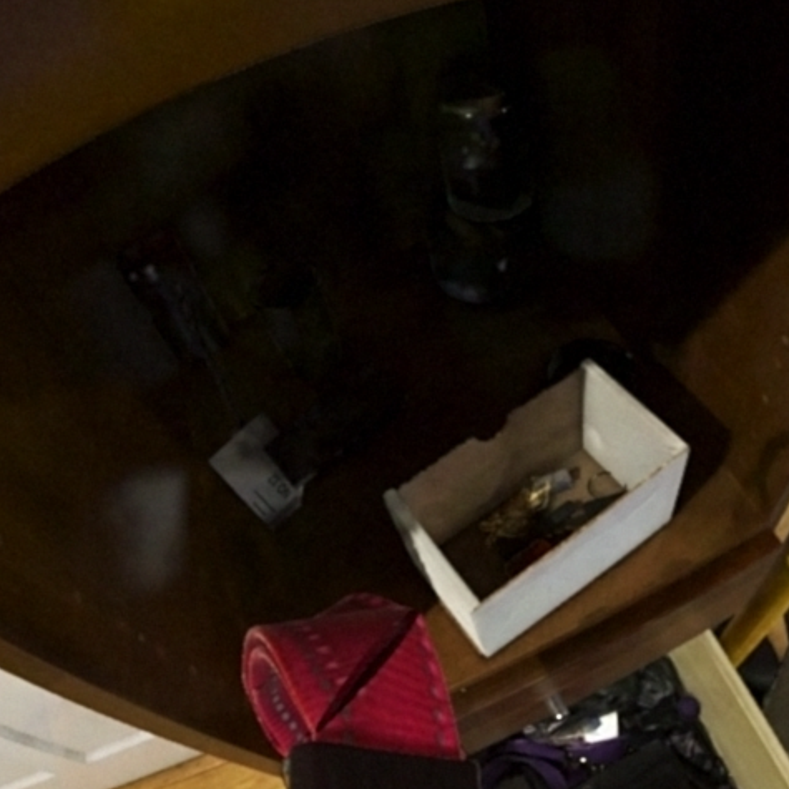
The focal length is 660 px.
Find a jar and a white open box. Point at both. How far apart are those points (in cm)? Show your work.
Jar: pixel (467, 113), depth ≈ 41.0 cm
White open box: pixel (439, 504), depth ≈ 38.2 cm
Gap across the image ≈ 26.4 cm
Depth gap = 41.0 − 38.2 = 2.8 cm
Total distance = √(gap across the image² + depth gap²) = √(26.4² + 2.8²) = 26.5 cm
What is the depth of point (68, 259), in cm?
33.7
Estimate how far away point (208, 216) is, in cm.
46.5
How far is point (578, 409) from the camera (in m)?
0.405
